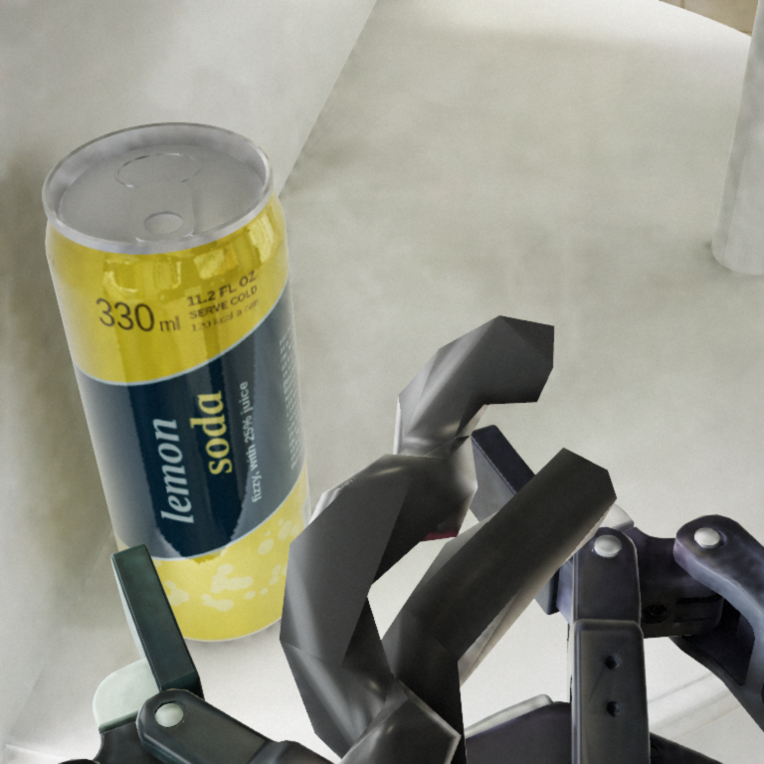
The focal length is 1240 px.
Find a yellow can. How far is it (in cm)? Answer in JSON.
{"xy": [208, 389], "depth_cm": 29.5}
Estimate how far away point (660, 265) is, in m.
0.501
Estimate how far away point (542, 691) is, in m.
0.352
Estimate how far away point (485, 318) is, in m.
0.478
